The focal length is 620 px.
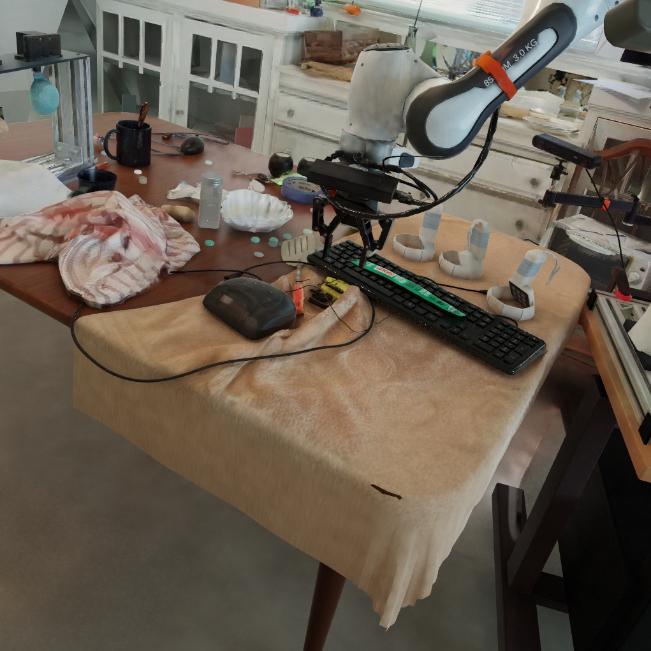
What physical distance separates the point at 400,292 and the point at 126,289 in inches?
18.67

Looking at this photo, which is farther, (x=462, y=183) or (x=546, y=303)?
(x=546, y=303)

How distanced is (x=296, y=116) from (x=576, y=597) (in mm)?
2278

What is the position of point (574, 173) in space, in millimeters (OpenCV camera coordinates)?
(962, -585, 2391)

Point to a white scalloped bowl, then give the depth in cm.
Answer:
[237, 212], 138.2 cm

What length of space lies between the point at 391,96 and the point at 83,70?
78.7 cm

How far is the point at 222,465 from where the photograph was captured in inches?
33.78

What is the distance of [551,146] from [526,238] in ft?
4.138

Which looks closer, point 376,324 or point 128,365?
point 128,365

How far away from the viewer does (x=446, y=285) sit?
124.2cm

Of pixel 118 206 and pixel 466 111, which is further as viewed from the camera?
pixel 118 206

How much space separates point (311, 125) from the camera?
284.4 centimetres

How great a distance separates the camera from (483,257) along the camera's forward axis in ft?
4.218

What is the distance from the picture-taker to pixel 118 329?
3.018 ft

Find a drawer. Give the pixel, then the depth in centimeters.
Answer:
(331, 118), 279.1 centimeters

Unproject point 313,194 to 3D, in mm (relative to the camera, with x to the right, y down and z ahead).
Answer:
(-30, -322, 1529)

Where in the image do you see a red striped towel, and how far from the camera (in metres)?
(94, 255), 1.029 metres

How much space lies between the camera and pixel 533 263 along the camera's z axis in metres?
1.146

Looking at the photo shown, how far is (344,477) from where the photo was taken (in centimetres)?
74.9

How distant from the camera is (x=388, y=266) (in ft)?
3.941

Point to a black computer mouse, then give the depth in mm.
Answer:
(196,141), 1741 mm
